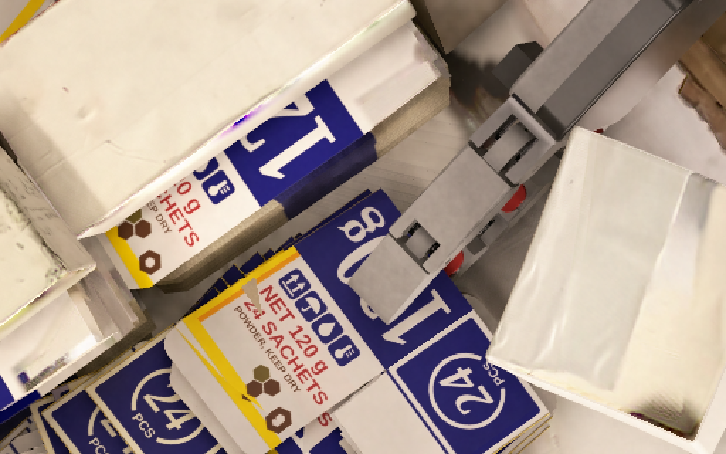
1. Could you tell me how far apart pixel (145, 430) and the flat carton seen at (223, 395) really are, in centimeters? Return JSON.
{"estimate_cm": 5}
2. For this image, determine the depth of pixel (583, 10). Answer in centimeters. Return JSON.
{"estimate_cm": 112}
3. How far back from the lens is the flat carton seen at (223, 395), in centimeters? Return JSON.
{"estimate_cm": 123}
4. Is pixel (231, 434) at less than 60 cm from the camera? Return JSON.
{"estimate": false}
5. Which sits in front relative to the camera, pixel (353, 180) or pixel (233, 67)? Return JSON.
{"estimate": "pixel (233, 67)"}
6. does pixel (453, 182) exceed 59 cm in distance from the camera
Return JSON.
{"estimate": true}
